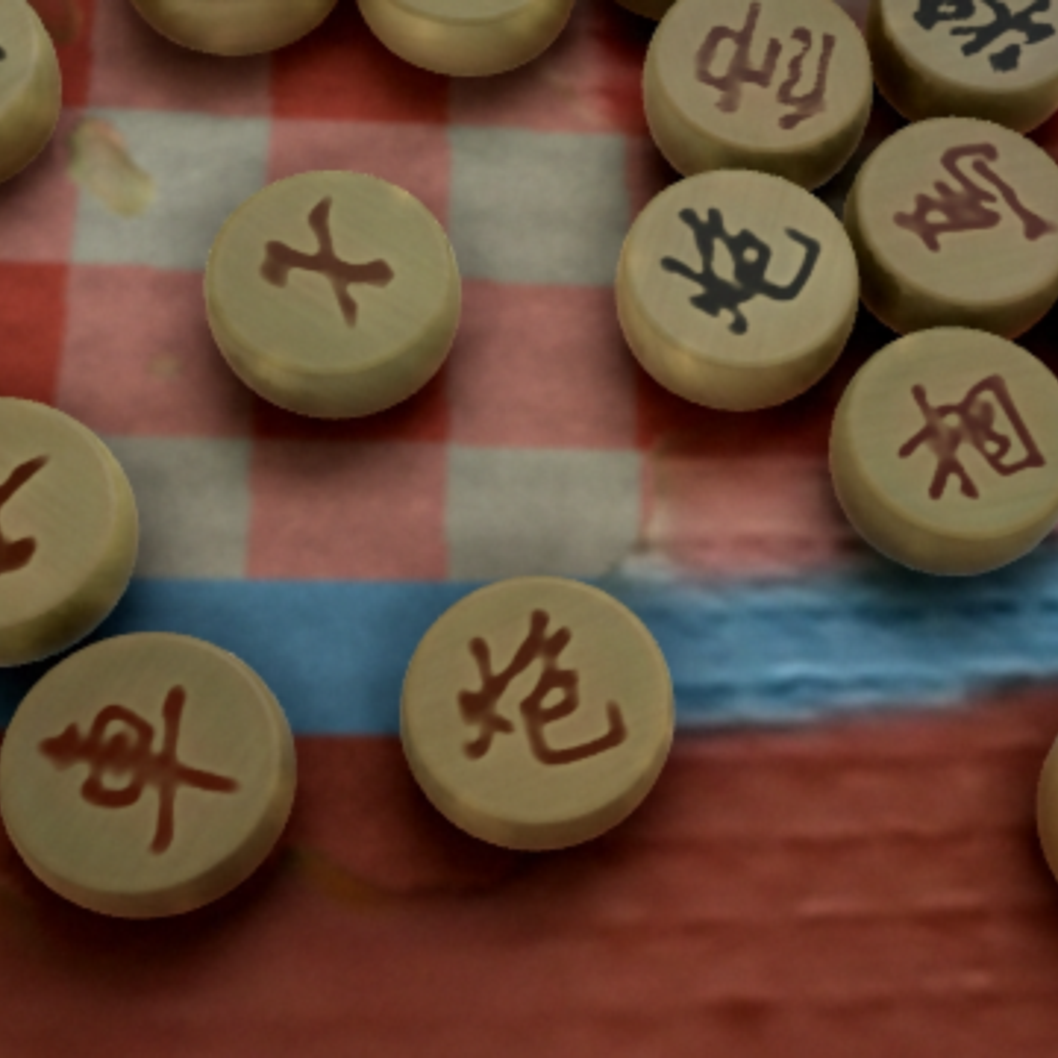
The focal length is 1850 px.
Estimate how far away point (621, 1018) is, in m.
0.175
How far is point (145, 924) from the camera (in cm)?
17.4
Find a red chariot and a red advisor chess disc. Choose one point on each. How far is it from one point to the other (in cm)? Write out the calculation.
Red chariot: pixel (177, 727), depth ~ 17.1 cm
Red advisor chess disc: pixel (295, 277), depth ~ 19.2 cm
Difference across the image ~ 4.5 cm
Depth difference = 19.2 - 17.1 = 2.1 cm
Total distance = sqrt(difference across the image**2 + depth difference**2) = sqrt(4.5**2 + 2.1**2) = 5.0 cm
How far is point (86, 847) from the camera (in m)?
0.166
